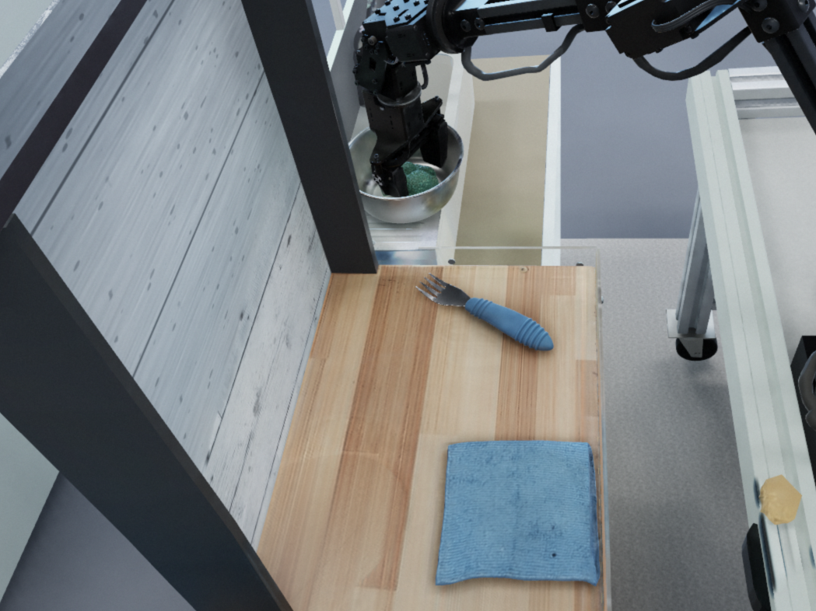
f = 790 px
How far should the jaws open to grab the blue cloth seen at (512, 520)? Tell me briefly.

110 mm wide.

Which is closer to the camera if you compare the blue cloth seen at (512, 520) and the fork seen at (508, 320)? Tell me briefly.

It's the blue cloth.

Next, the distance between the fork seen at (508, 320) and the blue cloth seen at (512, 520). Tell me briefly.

Looks like 175 mm.

